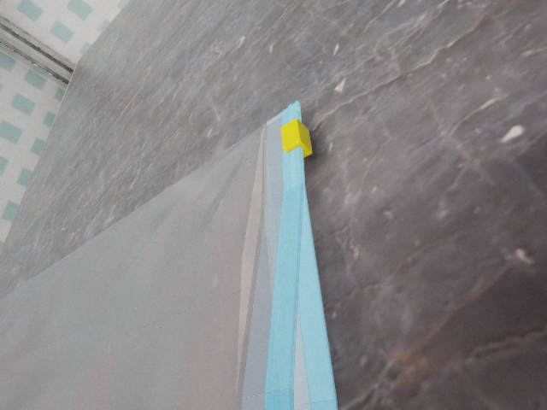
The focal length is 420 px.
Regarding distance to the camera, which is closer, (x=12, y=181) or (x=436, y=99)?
(x=436, y=99)

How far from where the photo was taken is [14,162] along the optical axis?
1.982 ft

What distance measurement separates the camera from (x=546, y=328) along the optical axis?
0.09 m

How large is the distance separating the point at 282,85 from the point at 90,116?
0.32 m

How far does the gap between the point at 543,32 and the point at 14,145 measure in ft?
2.22

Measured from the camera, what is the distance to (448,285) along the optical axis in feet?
0.35

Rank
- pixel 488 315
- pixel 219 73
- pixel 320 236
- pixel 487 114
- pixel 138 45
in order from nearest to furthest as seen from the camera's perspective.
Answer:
pixel 488 315
pixel 487 114
pixel 320 236
pixel 219 73
pixel 138 45

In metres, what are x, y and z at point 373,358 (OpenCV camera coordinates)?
(0.027, 0.041, 0.111)

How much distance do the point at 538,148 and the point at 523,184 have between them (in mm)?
10

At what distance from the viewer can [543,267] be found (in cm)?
9.3

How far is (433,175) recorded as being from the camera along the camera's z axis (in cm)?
12.2

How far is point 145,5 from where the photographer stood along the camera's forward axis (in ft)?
1.62

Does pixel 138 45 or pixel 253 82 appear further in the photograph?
pixel 138 45

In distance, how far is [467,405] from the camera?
0.09m

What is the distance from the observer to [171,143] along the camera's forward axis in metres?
0.27

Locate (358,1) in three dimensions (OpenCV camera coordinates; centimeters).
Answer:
(3.8, -9.2, 18.8)

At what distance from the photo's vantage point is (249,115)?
212mm

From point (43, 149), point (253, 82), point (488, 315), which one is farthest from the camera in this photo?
point (43, 149)

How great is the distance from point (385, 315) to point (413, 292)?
10 mm

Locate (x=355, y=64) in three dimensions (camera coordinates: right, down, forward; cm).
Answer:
(3.3, -5.7, 17.0)

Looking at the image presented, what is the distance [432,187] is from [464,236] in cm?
1.9

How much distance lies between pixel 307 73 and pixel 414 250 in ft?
0.35

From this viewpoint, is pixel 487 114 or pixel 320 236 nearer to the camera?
pixel 487 114
